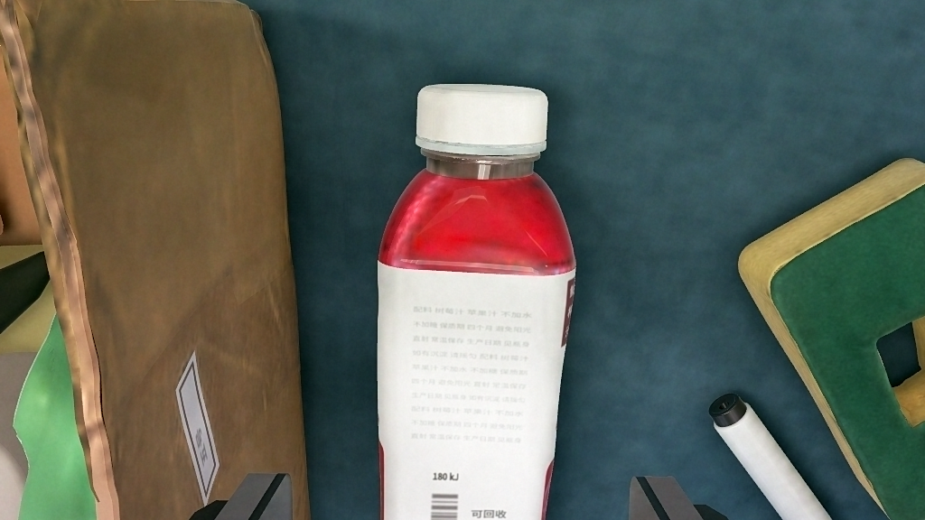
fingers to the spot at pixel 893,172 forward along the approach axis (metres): 0.143
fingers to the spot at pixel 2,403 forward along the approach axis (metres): 0.095
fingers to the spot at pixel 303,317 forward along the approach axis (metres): 0.172
